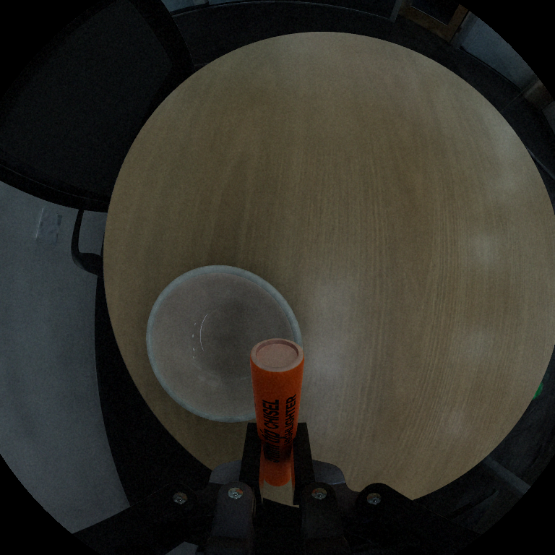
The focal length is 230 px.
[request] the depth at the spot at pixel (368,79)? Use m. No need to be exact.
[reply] 0.25 m
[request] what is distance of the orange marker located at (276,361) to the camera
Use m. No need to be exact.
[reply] 0.07 m
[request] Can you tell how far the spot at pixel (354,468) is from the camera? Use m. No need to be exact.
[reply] 0.21 m
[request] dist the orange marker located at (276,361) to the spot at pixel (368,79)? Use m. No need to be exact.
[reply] 0.43 m
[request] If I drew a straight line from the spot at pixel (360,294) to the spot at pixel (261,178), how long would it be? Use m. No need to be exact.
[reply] 0.17 m
